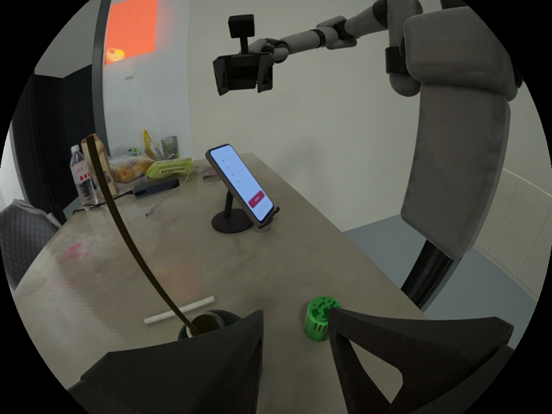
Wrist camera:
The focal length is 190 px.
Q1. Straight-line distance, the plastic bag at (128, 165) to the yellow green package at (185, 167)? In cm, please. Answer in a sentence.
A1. The distance separating the plastic bag at (128, 165) and the yellow green package at (185, 167) is roughly 28.7 cm.

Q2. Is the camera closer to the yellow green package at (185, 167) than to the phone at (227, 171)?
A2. no

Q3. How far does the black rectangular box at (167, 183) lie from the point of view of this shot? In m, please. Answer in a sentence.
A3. From the viewpoint of this photo, the black rectangular box at (167, 183) is 0.570 m away.

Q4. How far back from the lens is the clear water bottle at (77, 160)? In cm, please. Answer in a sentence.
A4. The distance between the lens and the clear water bottle at (77, 160) is 37.6 cm.

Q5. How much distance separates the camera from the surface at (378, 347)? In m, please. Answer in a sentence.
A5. Along the camera's viewing axis, the surface at (378, 347) is 0.037 m out.

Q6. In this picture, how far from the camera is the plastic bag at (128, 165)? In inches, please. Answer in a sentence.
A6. The estimated depth of the plastic bag at (128, 165) from the camera is 24.4 in.

